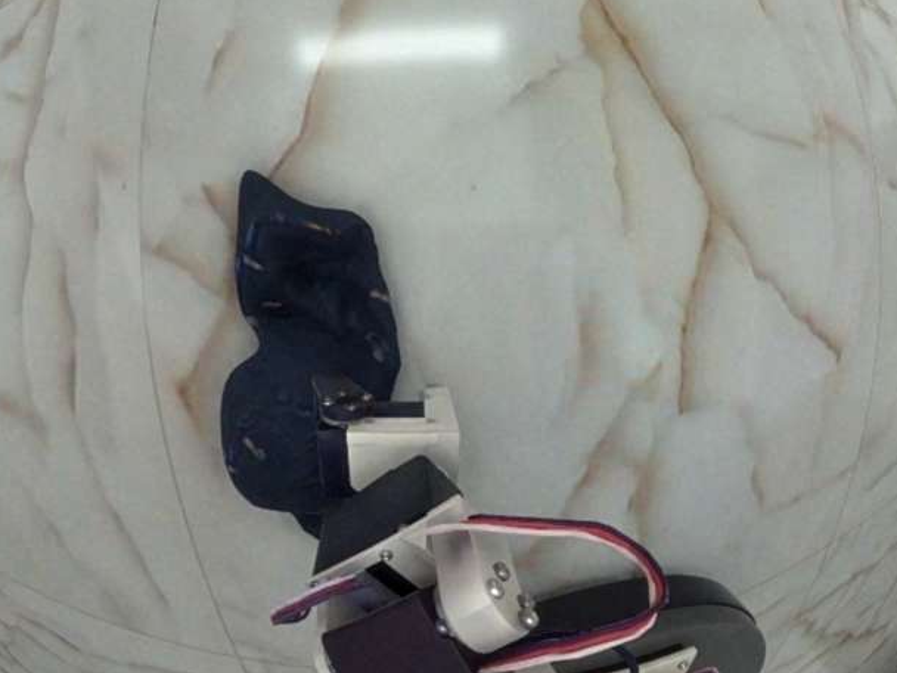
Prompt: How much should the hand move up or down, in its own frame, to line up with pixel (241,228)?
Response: up: 8.4 cm

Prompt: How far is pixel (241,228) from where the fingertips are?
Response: about 11.4 cm

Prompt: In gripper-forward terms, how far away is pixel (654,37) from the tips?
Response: about 4.4 cm

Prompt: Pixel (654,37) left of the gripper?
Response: nope

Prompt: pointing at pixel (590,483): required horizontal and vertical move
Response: right: 12.5 cm, down: 7.4 cm

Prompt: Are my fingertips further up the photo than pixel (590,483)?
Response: yep

